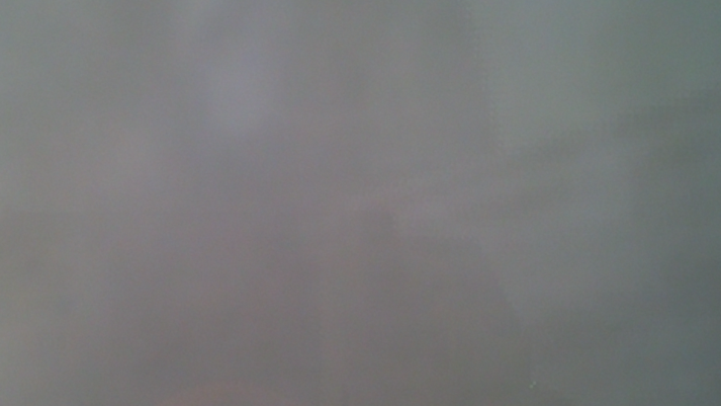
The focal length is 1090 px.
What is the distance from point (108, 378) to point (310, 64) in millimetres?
34

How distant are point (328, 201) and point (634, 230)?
28 millimetres

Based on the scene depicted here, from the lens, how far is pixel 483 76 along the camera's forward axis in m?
0.10

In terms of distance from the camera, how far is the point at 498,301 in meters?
0.10

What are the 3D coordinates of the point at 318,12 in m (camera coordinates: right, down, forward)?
(-0.004, -0.016, 0.094)

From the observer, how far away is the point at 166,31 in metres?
0.09

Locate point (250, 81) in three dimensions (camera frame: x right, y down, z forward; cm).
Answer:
(-1.0, -1.1, 9.5)

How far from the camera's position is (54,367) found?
97 mm

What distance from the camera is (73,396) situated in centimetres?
9.8

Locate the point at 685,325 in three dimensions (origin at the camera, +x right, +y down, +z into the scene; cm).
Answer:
(3.0, 1.1, 10.4)

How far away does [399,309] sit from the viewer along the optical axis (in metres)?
0.10

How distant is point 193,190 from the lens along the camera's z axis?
3.77 inches

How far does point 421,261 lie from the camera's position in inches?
3.93

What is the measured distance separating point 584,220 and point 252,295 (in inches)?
1.21

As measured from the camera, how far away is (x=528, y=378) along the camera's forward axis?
4.07 inches

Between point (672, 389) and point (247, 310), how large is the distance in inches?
1.60
